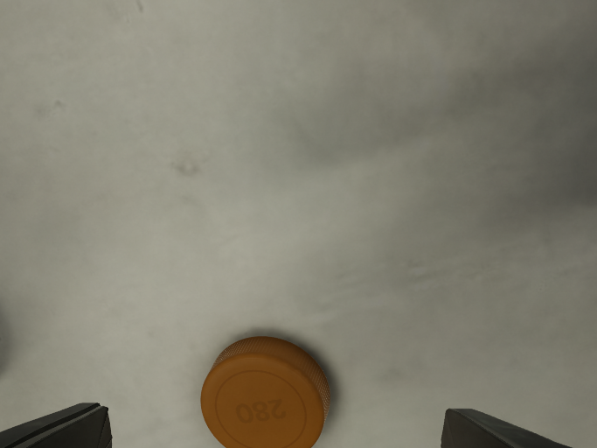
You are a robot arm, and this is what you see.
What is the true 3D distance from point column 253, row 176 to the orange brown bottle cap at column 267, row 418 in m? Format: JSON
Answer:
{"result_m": 0.074}
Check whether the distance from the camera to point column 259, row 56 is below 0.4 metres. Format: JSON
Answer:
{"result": true}
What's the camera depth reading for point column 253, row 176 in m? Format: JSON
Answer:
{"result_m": 0.206}
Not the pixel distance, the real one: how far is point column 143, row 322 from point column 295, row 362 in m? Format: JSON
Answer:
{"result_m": 0.052}
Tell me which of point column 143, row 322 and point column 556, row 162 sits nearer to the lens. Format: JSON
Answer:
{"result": "point column 556, row 162"}
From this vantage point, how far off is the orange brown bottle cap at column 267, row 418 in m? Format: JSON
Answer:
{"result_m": 0.219}
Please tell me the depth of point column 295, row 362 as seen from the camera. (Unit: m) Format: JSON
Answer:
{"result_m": 0.213}
